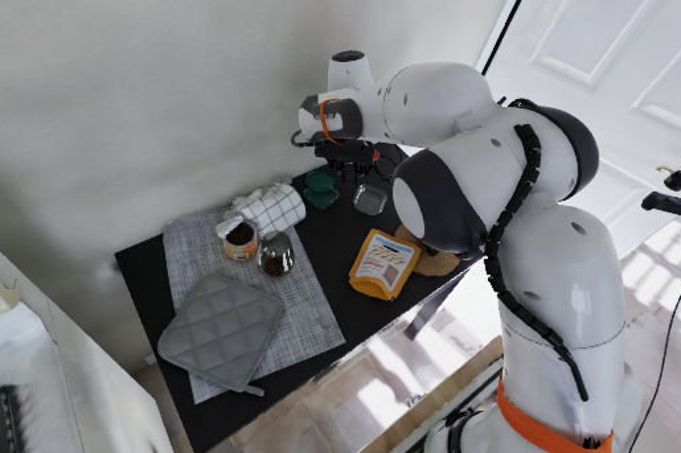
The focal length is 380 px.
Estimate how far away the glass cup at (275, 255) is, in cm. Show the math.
True span ~ 11.5 cm
Edges: (275, 230), (275, 279)
Span in the image = 279 - 230 = 49 px
Distance from the camera = focal length * true span / span in the image = 380 * 11.5 / 49 = 89.2 cm
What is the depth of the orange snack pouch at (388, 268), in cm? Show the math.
True span ~ 13.4 cm
Edges: (358, 254), (406, 277)
Span in the image = sqrt((406 - 358)**2 + (277 - 254)**2) = 53 px
Distance from the camera = focal length * true span / span in the image = 380 * 13.4 / 53 = 96.1 cm
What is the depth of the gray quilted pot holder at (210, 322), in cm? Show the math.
True span ~ 21.3 cm
Edges: (206, 378), (244, 283)
Span in the image = sqrt((244 - 206)**2 + (378 - 283)**2) = 102 px
Distance from the camera = focal length * true span / span in the image = 380 * 21.3 / 102 = 79.4 cm
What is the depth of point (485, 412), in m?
0.578
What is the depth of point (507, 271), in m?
0.360
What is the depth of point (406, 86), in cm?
45.2
